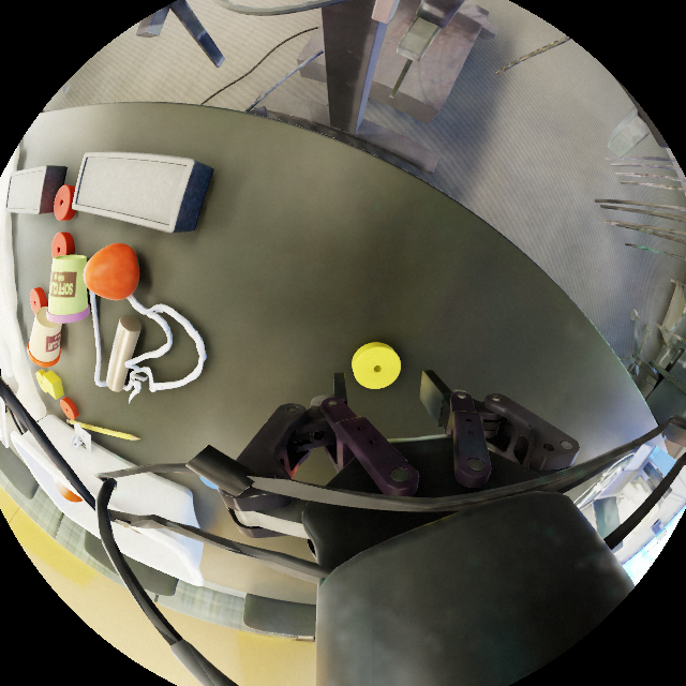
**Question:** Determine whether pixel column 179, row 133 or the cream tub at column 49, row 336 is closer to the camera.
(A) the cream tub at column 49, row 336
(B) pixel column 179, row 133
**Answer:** B

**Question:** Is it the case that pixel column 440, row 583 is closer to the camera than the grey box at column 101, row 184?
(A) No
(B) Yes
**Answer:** B

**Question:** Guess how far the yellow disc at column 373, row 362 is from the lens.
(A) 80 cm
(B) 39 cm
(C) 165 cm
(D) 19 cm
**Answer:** D

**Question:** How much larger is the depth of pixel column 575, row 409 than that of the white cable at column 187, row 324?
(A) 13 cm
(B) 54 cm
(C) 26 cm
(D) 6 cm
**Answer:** D

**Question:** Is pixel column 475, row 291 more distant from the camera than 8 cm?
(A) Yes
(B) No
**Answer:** A

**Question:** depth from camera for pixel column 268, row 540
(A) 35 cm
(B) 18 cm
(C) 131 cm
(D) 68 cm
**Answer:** A

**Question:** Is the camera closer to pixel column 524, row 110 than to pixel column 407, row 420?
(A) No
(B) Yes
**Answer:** A

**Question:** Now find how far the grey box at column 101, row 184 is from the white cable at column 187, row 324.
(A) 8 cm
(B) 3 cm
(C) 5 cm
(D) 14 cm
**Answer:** D

